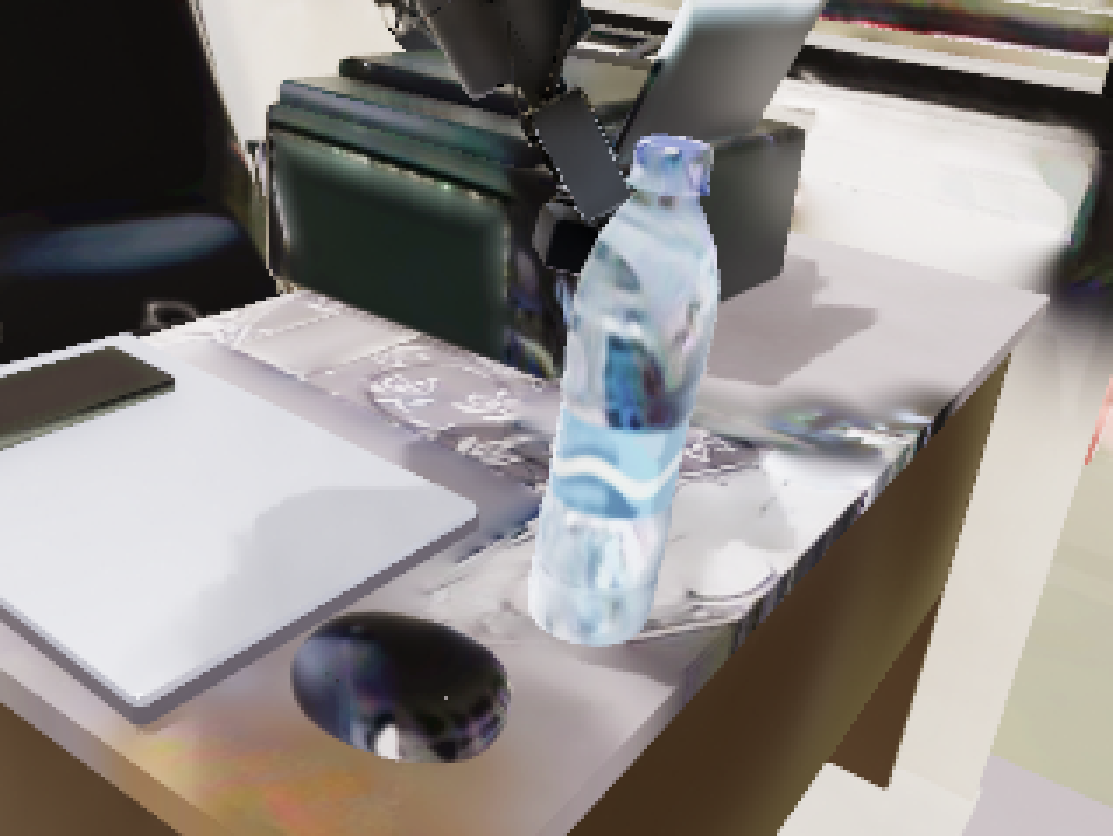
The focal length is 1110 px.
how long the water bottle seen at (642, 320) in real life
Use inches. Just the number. 8.2
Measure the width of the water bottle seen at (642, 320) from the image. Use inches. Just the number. 2.2
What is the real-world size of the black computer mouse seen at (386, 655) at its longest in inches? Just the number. 3.6
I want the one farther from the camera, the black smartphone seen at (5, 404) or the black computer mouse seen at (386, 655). black smartphone
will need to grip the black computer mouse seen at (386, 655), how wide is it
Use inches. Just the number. 2.3
